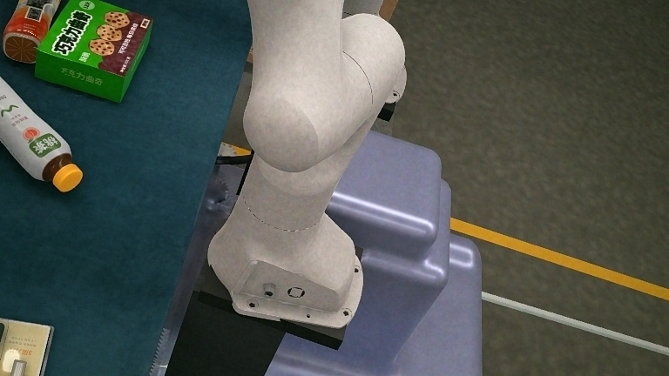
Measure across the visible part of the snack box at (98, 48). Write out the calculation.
Actual size: about 14.7 cm
Endpoints: (47, 32), (139, 62)
Apparent size = sqrt((139 - 47)^2 + (62 - 32)^2) = 97 px
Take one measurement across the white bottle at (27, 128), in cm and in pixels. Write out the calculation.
Actual size: about 6.1 cm
Endpoints: (7, 148), (39, 117)
Apparent size = sqrt((39 - 7)^2 + (148 - 117)^2) = 45 px
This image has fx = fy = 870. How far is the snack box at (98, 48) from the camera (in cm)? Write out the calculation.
Distance = focal length * actual size / apparent size = 870 * 14.7 / 97 = 131.8 cm
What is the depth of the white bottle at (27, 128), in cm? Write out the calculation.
Distance = focal length * actual size / apparent size = 870 * 6.1 / 45 = 117.9 cm
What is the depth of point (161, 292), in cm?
115.8
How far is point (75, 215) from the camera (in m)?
1.196
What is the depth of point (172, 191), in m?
1.277
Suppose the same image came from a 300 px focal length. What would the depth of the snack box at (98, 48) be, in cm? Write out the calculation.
Distance = focal length * actual size / apparent size = 300 * 14.7 / 97 = 45.5 cm
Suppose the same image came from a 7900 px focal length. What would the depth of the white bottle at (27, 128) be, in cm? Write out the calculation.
Distance = focal length * actual size / apparent size = 7900 * 6.1 / 45 = 1070.9 cm
